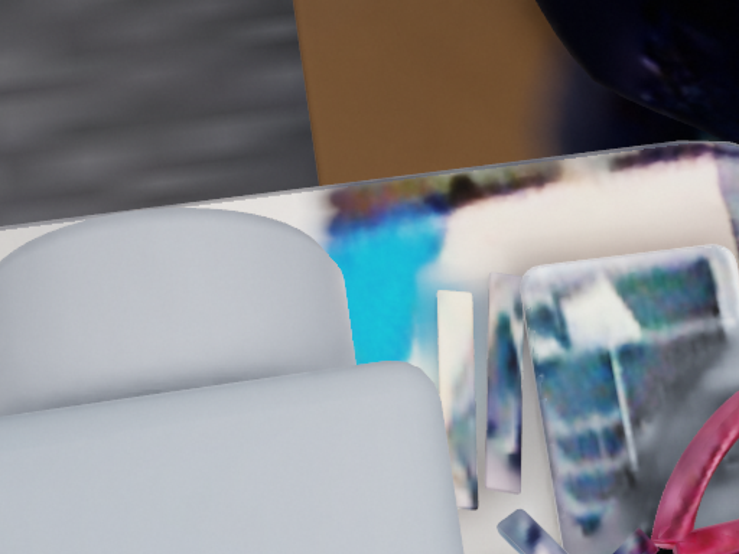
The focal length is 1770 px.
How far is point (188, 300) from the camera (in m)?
0.334
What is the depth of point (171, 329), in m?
0.332
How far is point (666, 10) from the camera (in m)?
0.988
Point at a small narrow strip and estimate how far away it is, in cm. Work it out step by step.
Position in the image: (507, 303)
Edges: (503, 491), (505, 274)
Size in pixels = √((505 − 503)² + (491 − 274)²) = 217 px
Actual size ≈ 7.3 cm
Depth = focal length × actual size / size in pixels = 1770 × 7.3 / 217 = 59.5 cm
